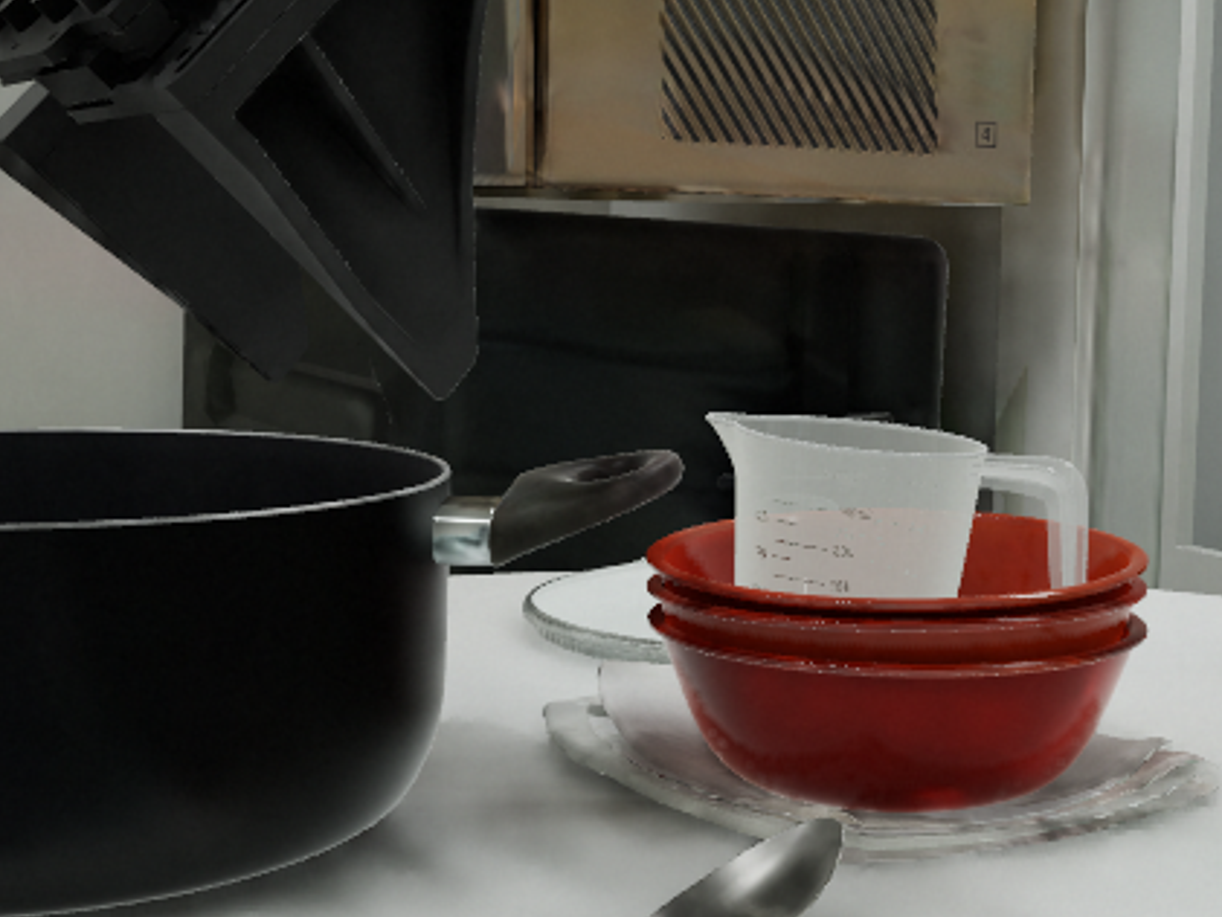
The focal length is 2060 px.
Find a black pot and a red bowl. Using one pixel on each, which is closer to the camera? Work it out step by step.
Black pot: at (13, 674), depth ~ 50.4 cm
Red bowl: at (985, 744), depth ~ 61.7 cm
Compare the depths: 50.4 < 61.7
Closer to the camera: black pot
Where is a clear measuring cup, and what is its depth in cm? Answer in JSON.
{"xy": [822, 503], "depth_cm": 63.6}
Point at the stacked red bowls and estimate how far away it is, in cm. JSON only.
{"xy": [968, 651], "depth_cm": 60.4}
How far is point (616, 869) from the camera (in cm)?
59.1
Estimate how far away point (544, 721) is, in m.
0.765
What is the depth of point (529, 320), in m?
1.200
